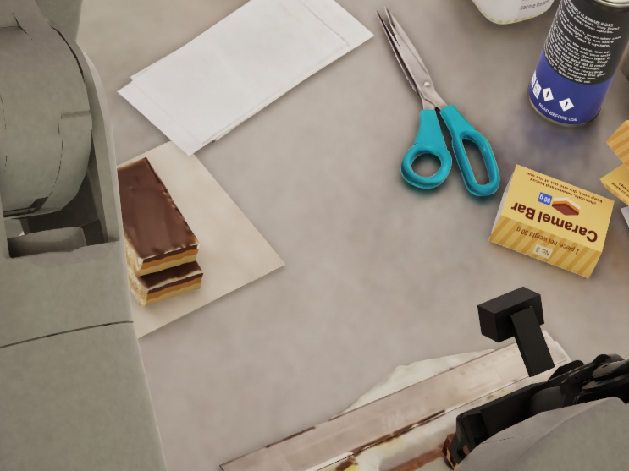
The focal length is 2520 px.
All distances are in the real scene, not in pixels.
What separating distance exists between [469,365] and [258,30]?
1.286 ft

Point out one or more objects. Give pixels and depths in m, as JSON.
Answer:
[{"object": "teal handled scissors", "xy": [433, 135], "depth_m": 2.237}, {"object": "long ruler", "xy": [477, 384], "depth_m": 2.092}, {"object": "paper strip", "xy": [204, 111], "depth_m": 2.216}, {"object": "yellow caramel bar sleeve", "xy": [575, 243], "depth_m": 2.176}]

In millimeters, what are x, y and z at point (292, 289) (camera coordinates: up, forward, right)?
(-46, 2121, -19)

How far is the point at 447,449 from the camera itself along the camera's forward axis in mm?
2038

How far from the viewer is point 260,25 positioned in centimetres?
228.9

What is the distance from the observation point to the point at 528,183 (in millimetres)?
2202

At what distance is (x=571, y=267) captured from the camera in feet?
7.164

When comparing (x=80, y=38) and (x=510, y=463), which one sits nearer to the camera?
(x=510, y=463)

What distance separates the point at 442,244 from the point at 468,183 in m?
0.069

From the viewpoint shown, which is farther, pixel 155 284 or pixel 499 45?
pixel 499 45

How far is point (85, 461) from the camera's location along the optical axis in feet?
4.754

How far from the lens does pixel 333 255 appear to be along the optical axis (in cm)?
215.0

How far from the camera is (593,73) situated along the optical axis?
2229 mm

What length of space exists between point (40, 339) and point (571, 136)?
927mm

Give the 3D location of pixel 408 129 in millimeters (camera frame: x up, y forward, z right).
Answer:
(95, 2251, 84)

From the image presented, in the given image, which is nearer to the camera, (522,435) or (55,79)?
(55,79)

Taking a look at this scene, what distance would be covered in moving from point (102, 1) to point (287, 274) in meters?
0.333

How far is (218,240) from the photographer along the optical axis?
213.6cm
